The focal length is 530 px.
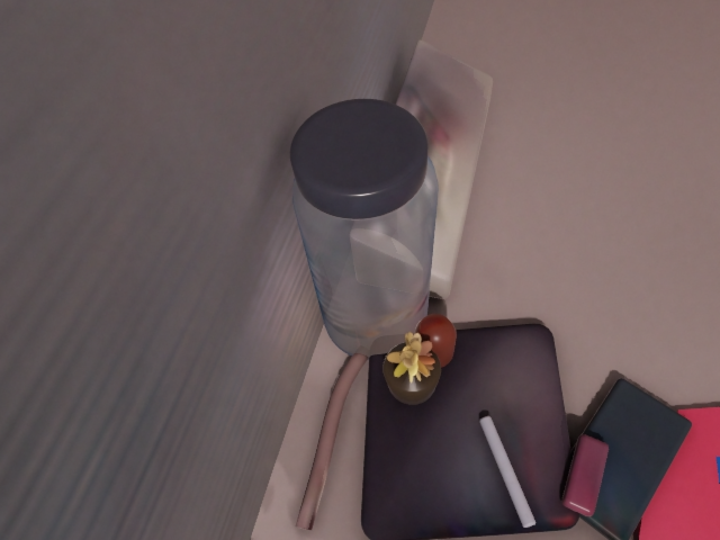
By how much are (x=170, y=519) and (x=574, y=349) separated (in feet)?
0.943

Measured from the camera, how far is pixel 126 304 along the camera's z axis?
17.1 cm

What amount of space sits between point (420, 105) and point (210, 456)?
0.330 metres

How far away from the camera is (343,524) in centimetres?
33.1

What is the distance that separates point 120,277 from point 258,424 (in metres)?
0.172

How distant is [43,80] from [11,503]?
0.108m

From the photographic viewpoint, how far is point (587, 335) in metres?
0.386

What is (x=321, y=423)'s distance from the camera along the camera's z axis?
36.7 centimetres

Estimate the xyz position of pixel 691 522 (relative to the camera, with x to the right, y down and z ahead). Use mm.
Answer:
(196, 149, 311)

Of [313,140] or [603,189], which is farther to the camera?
[603,189]

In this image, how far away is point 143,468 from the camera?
7.81 inches

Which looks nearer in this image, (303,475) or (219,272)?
(219,272)

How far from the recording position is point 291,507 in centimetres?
33.8

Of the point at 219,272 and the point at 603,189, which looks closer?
the point at 219,272

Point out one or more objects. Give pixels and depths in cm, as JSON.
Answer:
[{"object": "white pen", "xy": [513, 487], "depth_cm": 31.4}, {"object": "dusty pink strap", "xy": [322, 446], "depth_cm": 34.7}, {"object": "dark pink eraser", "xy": [587, 471], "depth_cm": 31.5}, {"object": "small potted flower", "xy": [419, 377], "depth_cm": 32.5}]

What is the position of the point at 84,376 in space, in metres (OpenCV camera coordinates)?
(-0.082, 0.032, 0.157)

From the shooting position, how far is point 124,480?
0.187 m

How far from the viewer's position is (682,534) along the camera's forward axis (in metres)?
0.308
